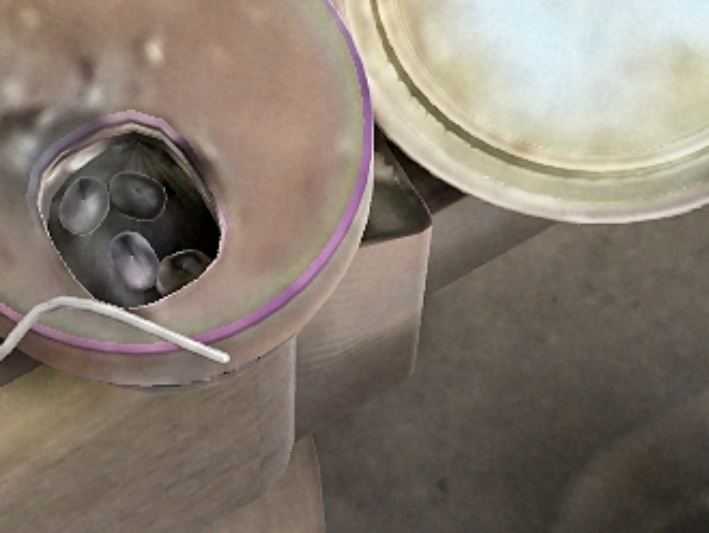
Prompt: i need the depth for the spot at pixel <553, 291>
(in cm) Write numbers in words.
Response: Sixty-seven centimetres

Prompt: Does the gap between the lens and the spot at pixel <319, 179> exceed 30 centimetres? Reply YES or NO.
Response: YES

Prompt: I'd like to know how much farther the spot at pixel <450, 44> is than the spot at pixel <248, 261> from where the camera is. (in cm) Write numbers in words.
Response: Seven centimetres

Prompt: What's the depth of the spot at pixel <271, 301> in this frame, in cm? Write numbers in words.
Response: Forty-eight centimetres

Prompt: Tell me the distance from the viewpoint to the spot at pixel <368, 280>. (in cm) Write numbers in words.
Response: Fifty-six centimetres

Prompt: From the camera, how far is the spot at pixel <688, 1>, in cm? Write numbers in words.
Response: Fifty-six centimetres

Prompt: Give the 3D distance separating the spot at pixel <248, 261> and the spot at pixel <553, 291>. (in cm) Write numbers in words.
Response: Nineteen centimetres

